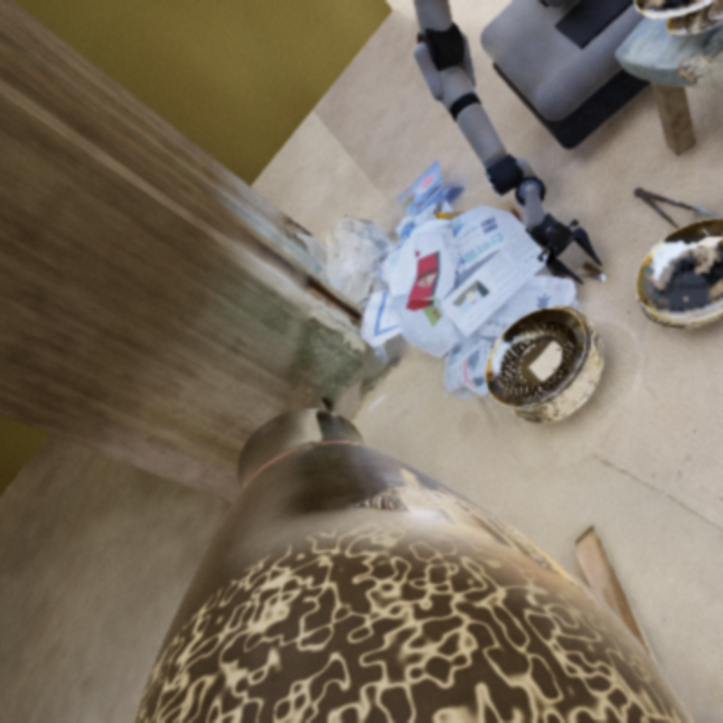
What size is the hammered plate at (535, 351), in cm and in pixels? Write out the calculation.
Real span: about 20.8 cm
Edges: (493, 399), (576, 316)
Span in the image = sqrt((576 - 493)^2 + (399 - 316)^2) = 117 px
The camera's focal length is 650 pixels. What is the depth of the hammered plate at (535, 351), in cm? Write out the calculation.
Distance from the camera = focal length * real span / span in the image = 650 * 20.8 / 117 = 115.6 cm
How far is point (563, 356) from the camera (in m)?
1.153
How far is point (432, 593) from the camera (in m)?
0.599
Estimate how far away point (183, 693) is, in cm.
59.0
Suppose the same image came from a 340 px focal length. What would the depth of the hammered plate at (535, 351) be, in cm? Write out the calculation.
Distance from the camera = focal length * real span / span in the image = 340 * 20.8 / 117 = 60.4 cm
